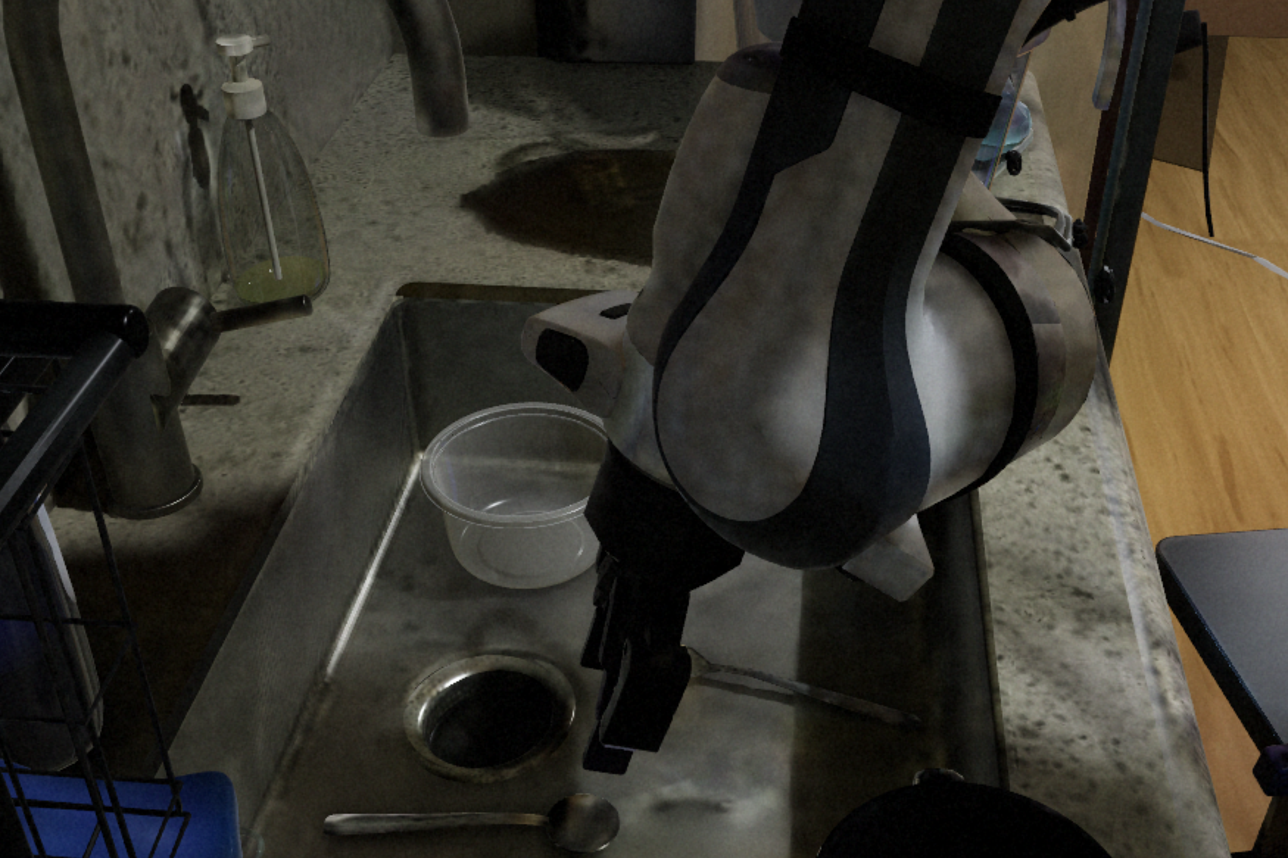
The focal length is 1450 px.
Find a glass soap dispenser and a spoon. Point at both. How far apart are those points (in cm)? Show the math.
Glass soap dispenser: at (270, 231), depth ≈ 95.5 cm
Spoon: at (583, 830), depth ≈ 81.2 cm
Offset across the image ≈ 41.5 cm
Depth offset = 95.5 − 81.2 = 14.3 cm
Distance = √(offset across the image² + depth offset²) = √(41.5² + 14.3²) = 43.9 cm
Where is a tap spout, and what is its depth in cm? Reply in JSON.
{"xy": [59, 134], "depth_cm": 69.2}
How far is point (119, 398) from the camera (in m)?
0.77
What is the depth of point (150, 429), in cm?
78.3
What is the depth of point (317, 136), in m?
1.21
